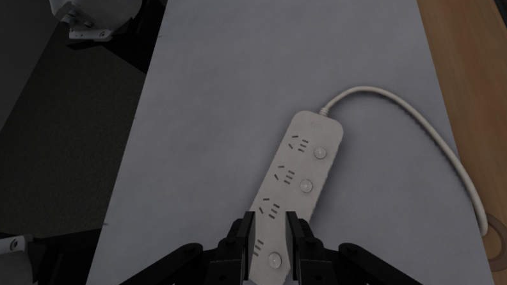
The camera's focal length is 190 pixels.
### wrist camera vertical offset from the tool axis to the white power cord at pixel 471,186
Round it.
The TCP, moving up or down in the tool frame to center on the white power cord, needs to go 0.01 metres up.

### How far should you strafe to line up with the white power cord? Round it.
The side-to-side move that centers the gripper on the white power cord is 0.22 metres right.

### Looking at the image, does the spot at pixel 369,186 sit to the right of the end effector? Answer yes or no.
Yes.

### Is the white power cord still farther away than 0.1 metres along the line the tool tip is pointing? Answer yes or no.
No.

